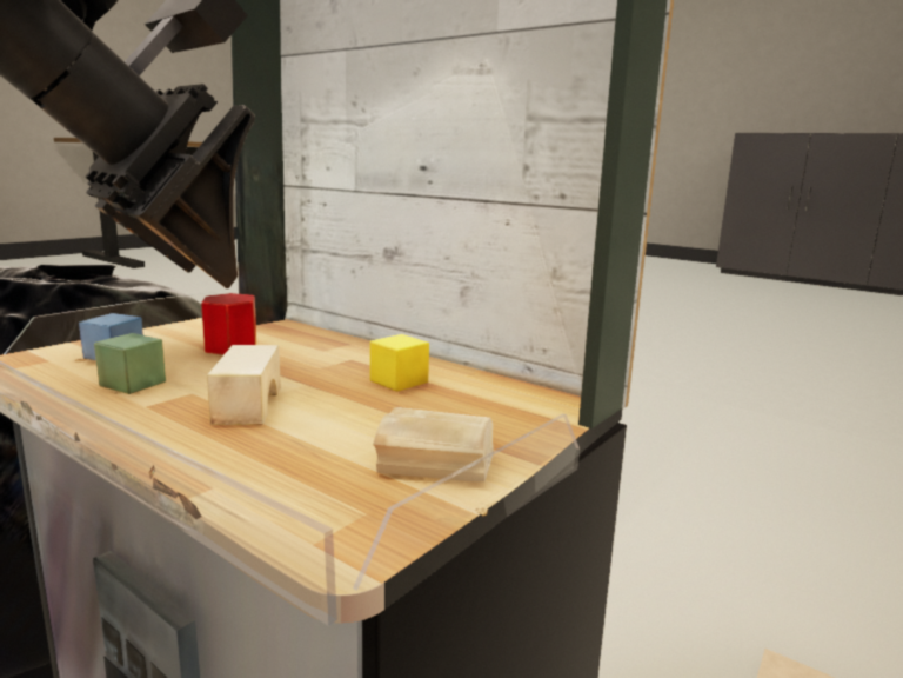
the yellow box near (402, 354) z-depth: 422 mm
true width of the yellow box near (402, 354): 40 mm
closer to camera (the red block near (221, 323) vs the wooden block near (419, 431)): the wooden block
